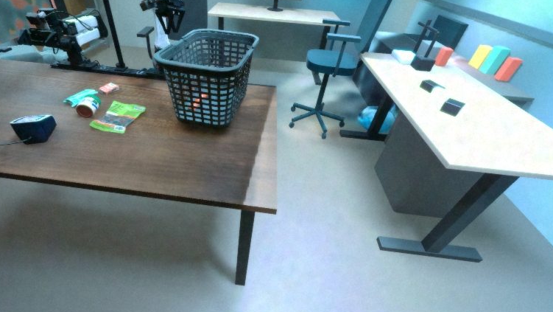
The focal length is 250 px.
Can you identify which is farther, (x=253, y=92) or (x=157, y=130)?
(x=253, y=92)

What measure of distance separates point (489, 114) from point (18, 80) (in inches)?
92.61

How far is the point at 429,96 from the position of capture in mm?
1450

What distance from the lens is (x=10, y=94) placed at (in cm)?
93.4

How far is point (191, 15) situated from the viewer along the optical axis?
2164 mm

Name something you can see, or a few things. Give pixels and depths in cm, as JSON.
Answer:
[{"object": "barcode scanner", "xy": [25, 127], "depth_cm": 69.6}, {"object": "green packet", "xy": [125, 114], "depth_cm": 92.2}, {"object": "grey plastic basket", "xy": [219, 110], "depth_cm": 85.9}]

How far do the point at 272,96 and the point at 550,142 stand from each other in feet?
3.984

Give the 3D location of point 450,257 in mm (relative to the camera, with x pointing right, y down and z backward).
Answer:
(935, 558, -1587)

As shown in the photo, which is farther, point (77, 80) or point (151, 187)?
point (77, 80)

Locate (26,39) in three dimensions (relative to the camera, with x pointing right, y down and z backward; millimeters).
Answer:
(-1095, -507, -900)

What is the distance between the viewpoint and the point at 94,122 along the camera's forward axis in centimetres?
84.4

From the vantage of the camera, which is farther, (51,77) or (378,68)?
(378,68)

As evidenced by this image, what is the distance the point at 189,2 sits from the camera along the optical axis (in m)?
2.108

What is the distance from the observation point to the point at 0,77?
1.021 meters

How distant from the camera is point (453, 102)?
133.0 cm

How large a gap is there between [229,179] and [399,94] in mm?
1140

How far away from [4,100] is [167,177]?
0.900 metres

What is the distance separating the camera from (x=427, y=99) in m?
1.457
